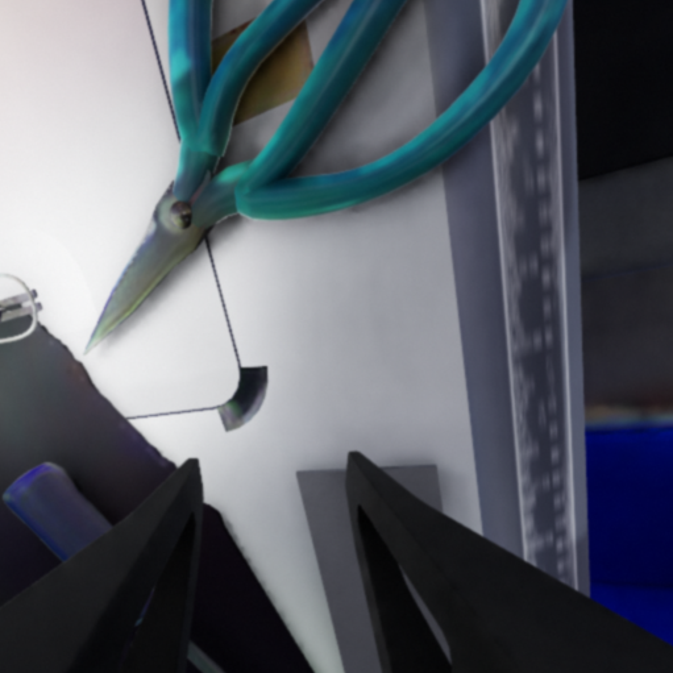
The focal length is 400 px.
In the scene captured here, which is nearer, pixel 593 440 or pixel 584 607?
pixel 584 607

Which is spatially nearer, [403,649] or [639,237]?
[403,649]

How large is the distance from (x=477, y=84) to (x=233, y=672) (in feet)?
0.856

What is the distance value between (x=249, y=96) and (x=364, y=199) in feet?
0.161

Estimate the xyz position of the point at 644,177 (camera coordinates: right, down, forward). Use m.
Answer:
(0.369, -0.187, 0.611)

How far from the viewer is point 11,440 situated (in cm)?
17.4

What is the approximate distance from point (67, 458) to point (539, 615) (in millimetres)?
199

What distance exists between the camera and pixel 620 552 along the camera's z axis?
2.919ft

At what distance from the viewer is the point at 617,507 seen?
877 mm

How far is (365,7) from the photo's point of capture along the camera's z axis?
0.371 feet

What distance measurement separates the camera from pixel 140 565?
0.183 feet

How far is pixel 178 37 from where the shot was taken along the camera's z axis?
0.121 m

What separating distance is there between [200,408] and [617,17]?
67.8 cm

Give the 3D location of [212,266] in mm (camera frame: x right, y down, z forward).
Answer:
(-47, -23, 144)

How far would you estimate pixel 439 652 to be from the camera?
8.2cm

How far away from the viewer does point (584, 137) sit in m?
0.606
